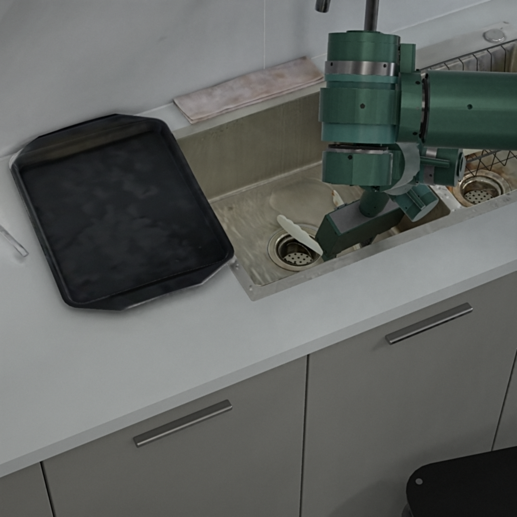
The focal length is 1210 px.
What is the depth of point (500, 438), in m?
2.42
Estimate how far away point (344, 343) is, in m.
1.91
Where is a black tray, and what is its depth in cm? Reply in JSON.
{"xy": [153, 236], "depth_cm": 196.4}
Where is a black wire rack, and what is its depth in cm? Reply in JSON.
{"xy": [473, 53], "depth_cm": 228.3}
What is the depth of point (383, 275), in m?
1.91
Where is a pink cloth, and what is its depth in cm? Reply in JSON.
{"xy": [267, 81], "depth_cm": 222.5}
